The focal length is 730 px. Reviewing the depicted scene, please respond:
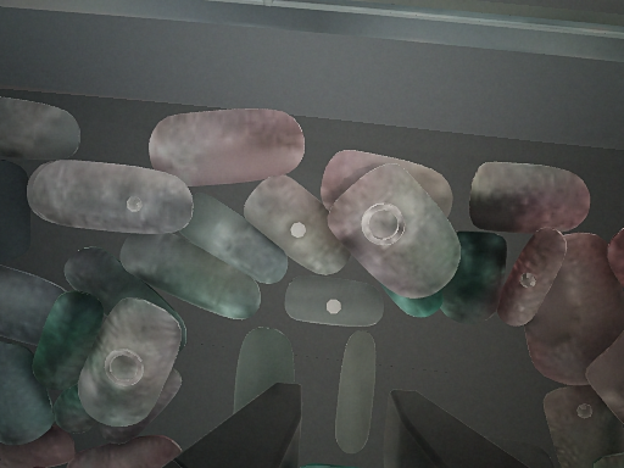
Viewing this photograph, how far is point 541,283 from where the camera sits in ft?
0.363

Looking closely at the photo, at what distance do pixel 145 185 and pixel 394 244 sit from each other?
0.128 ft

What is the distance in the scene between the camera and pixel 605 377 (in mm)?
111

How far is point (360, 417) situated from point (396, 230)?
34 mm

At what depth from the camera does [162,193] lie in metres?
0.112

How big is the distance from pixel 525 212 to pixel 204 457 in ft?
0.204

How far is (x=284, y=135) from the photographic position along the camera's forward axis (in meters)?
0.111

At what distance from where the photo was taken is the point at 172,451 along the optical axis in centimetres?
12.5

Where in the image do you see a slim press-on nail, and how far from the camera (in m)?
[357,414], 0.121 m

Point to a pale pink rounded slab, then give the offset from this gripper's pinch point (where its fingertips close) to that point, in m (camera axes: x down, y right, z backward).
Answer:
(256,154), offset (-0.040, -0.013, -0.003)

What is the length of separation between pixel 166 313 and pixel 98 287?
13 millimetres

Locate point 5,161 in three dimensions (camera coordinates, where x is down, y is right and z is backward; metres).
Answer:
(-0.012, -0.049, -0.117)

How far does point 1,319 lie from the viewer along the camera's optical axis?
4.78 inches

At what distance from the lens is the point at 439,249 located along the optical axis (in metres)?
0.110

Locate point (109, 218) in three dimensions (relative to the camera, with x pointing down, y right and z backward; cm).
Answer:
(-0.2, -3.2, -11.4)

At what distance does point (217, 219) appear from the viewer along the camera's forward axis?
11.6cm
